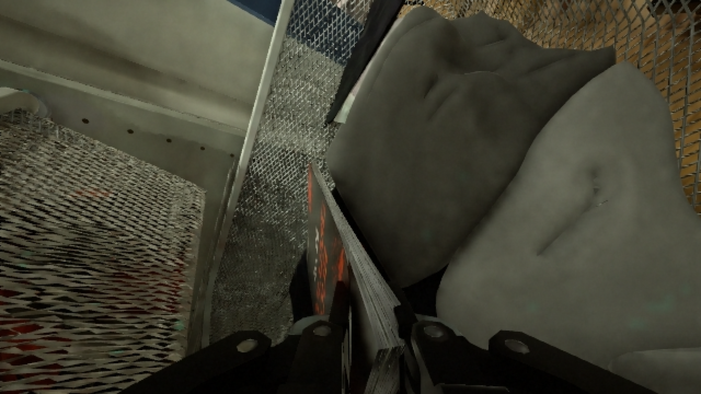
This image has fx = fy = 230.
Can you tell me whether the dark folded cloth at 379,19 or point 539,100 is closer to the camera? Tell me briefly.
Depth-wise, of the dark folded cloth at 379,19 and point 539,100, the nearer is point 539,100.
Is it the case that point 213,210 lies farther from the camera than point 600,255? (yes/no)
Yes
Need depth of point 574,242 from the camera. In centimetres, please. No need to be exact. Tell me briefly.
In this image, the depth of point 574,242 is roughly 9 centimetres.
